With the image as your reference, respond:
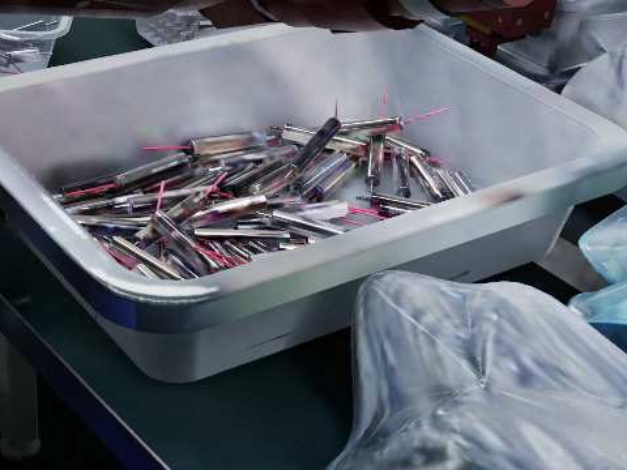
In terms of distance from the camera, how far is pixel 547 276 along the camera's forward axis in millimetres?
789

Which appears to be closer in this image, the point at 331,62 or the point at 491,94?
the point at 491,94

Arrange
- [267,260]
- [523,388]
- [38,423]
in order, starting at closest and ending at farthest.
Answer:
1. [523,388]
2. [267,260]
3. [38,423]

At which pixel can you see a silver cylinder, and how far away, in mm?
(259,204), 796 mm

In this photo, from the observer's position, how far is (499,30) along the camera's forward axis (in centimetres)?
84.7

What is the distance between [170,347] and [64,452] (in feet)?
3.675

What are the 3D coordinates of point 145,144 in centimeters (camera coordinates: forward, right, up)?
(83.7, -11.3, 6.1)

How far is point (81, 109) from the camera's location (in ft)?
2.632

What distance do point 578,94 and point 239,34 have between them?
237 millimetres

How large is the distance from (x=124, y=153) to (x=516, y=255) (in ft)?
0.878

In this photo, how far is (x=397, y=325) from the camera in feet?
1.998

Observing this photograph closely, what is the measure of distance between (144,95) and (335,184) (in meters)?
0.141

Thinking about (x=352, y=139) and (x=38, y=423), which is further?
(x=38, y=423)

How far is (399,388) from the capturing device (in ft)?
1.983

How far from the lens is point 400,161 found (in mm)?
872

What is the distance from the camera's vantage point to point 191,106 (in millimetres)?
850

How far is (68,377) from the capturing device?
670mm

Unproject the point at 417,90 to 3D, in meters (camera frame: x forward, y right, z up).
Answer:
(0.900, 0.075, 0.105)
